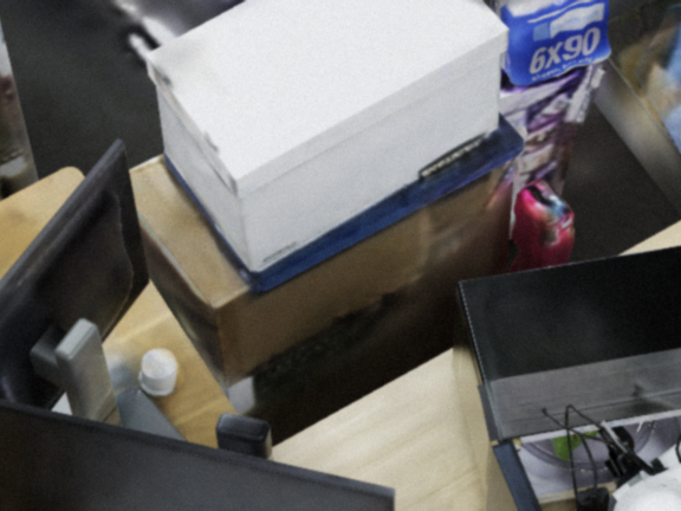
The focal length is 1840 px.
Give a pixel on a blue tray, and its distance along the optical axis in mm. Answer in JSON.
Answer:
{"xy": [343, 232], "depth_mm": 2946}

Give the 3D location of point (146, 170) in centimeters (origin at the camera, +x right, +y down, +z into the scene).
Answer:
(-32.5, -14.1, 307.3)

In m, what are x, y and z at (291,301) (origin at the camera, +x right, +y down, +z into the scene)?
(-0.081, 0.075, 3.045)

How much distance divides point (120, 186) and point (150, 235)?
50.4cm

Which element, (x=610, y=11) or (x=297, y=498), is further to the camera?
(x=610, y=11)

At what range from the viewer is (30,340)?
245.7 cm

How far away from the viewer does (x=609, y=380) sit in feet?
8.508

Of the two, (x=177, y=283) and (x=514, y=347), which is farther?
(x=177, y=283)

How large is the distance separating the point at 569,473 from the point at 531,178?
1049 millimetres

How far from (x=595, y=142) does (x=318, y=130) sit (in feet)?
4.530

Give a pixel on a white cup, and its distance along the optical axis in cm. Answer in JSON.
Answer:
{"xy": [162, 364], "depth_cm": 276.8}

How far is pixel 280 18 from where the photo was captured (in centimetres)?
288.1

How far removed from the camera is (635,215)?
3887 millimetres

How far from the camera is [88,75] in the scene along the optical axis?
413.7cm

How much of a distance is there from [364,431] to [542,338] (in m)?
0.364

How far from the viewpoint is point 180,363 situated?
282.1 cm

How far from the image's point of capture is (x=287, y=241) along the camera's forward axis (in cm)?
291.1

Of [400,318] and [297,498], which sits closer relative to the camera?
[297,498]

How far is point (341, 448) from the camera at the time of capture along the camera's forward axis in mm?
2831

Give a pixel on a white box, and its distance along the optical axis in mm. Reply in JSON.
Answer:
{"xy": [270, 85], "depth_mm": 2804}
